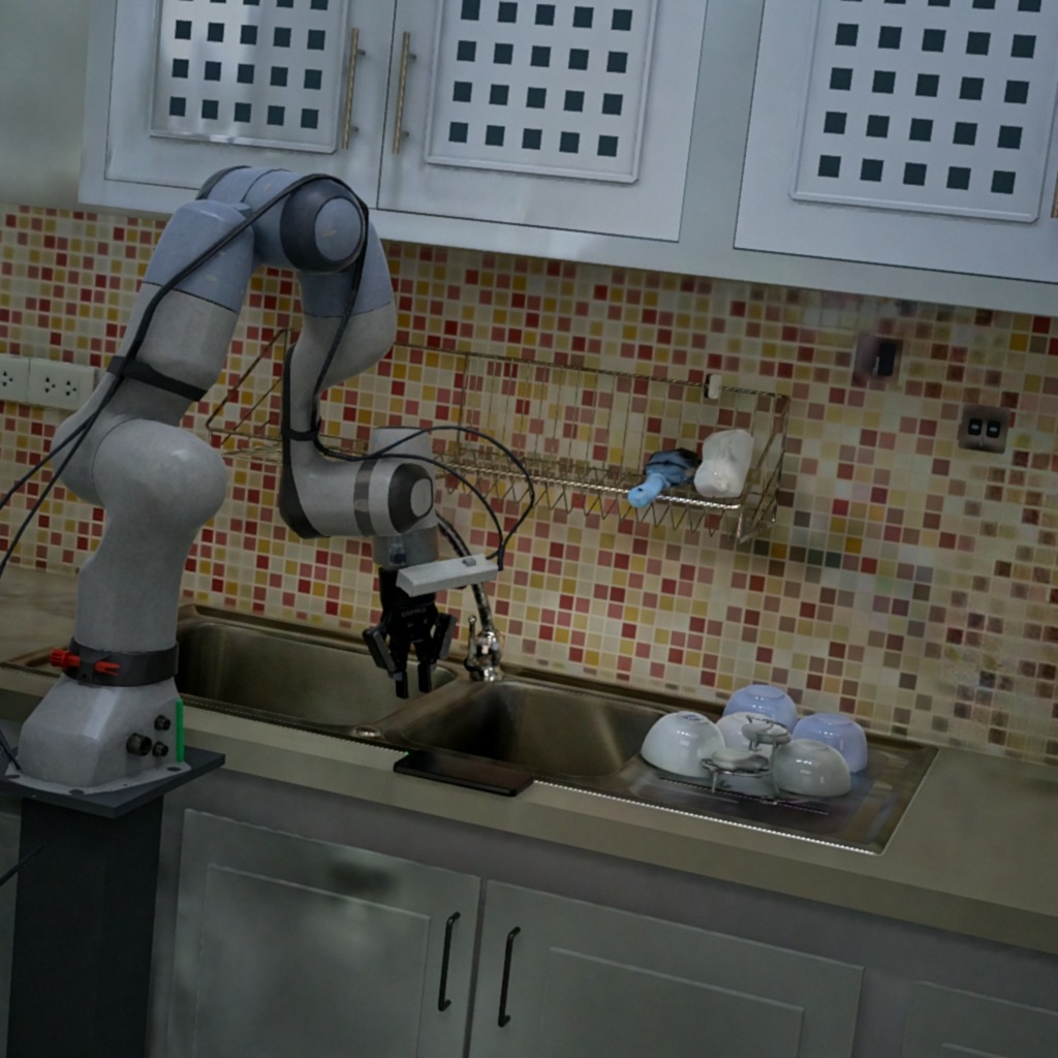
Is the metal wire dish rack seen at (714,390) nearer the camera than the black phone, or is it the reverse?
the black phone
What is the maximum extent of the white translucent block seen at (723,475)?
around 0.3 ft
Which of the two, the white bowl seen at (686,746) or the white wall power outlet seen at (57,386), is further from the camera?
the white wall power outlet
